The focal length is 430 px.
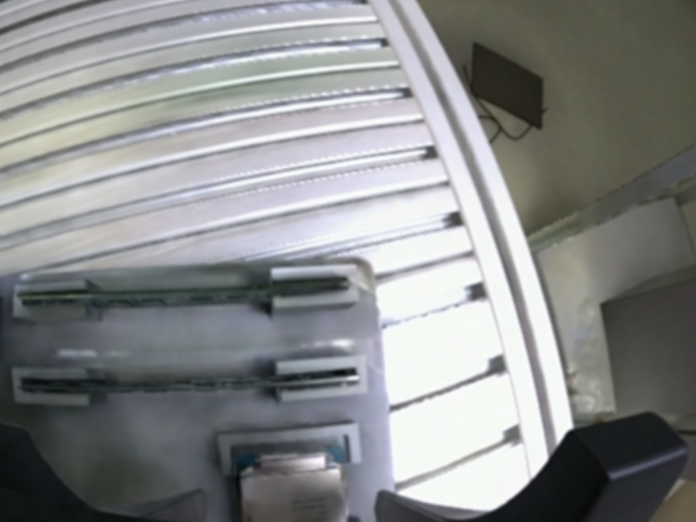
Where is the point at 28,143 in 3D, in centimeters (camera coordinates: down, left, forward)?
(-6.5, 17.1, 17.8)

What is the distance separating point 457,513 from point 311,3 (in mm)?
289

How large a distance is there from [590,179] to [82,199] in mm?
1345

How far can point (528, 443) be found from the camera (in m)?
0.201

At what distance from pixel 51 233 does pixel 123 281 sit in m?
0.059

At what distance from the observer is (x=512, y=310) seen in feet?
0.710

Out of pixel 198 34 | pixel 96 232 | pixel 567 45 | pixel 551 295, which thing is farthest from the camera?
pixel 567 45

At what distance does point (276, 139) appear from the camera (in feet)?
0.694

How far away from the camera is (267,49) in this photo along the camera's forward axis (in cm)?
22.5

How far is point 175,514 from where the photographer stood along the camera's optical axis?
3.77 inches

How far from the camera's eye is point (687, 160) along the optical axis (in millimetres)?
489

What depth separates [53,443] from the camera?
14.5 cm

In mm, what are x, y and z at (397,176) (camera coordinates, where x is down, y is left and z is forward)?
(-44, -27, 220)

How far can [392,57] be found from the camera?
241 millimetres

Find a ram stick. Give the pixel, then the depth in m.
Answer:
(252, 382), 0.154 m

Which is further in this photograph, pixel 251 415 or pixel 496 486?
pixel 496 486

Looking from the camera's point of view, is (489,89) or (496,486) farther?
(489,89)

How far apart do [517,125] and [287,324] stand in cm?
117.0
